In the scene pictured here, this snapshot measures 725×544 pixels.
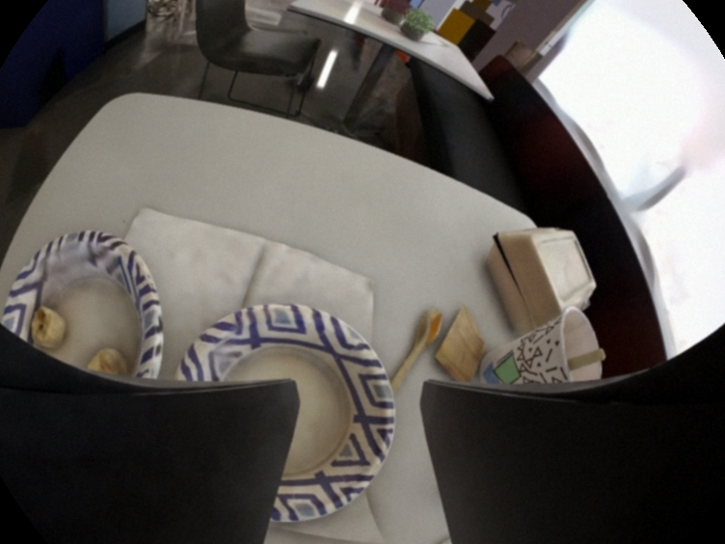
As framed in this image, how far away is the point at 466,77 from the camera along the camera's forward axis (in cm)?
80.8

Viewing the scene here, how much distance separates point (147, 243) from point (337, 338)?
0.595 ft

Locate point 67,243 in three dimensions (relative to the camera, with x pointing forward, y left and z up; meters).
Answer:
(0.135, 0.224, 0.021)

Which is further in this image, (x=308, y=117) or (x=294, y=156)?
(x=308, y=117)

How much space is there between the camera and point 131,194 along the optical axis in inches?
8.15

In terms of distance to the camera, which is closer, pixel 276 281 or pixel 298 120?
pixel 276 281

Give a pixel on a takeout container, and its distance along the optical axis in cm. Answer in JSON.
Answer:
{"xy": [536, 297], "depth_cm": 29.3}

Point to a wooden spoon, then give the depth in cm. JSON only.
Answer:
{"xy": [433, 324], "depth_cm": 28.3}

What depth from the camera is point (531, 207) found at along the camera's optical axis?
1.090m

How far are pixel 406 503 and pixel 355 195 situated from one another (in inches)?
12.59

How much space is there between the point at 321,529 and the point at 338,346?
13.9 cm

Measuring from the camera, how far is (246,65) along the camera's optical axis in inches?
32.50

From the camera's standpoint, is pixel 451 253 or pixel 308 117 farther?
pixel 308 117

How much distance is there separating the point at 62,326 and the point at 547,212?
4.463 ft

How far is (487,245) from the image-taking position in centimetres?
38.8

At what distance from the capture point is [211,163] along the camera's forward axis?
0.259m

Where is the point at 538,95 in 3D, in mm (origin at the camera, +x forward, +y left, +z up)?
(1157, -958, 967)

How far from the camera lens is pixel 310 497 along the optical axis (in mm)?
149

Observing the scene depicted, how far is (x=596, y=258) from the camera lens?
2.541ft
